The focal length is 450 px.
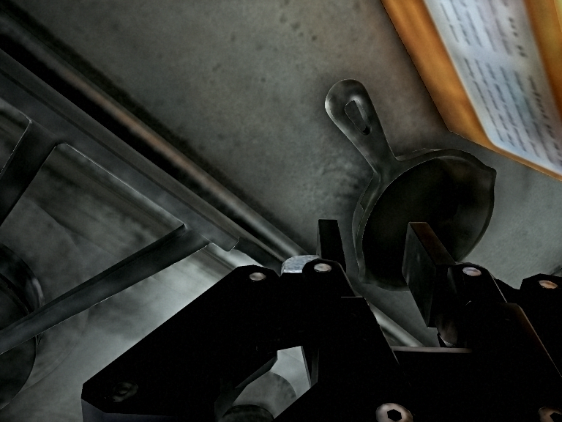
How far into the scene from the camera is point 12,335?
0.183 metres

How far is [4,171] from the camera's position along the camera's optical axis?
0.504ft

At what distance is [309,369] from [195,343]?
3.8 cm

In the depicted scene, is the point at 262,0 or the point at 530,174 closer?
the point at 262,0

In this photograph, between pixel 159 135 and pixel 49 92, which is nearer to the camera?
pixel 49 92

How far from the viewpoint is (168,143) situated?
0.212 meters

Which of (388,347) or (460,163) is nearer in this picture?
(388,347)

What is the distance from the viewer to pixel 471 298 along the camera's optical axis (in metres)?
0.112

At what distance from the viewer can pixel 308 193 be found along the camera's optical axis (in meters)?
0.255

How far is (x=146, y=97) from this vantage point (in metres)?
0.201

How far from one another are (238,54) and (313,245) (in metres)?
0.120

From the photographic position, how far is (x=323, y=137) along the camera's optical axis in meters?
0.241

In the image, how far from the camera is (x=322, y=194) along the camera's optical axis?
0.258m

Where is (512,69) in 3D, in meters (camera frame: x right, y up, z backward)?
(0.086, 0.052, -0.167)

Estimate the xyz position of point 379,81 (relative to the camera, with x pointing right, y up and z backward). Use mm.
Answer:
(52, 68, -238)

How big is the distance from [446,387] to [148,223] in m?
0.197

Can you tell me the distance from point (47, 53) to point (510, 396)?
188 millimetres

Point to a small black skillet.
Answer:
(466,216)
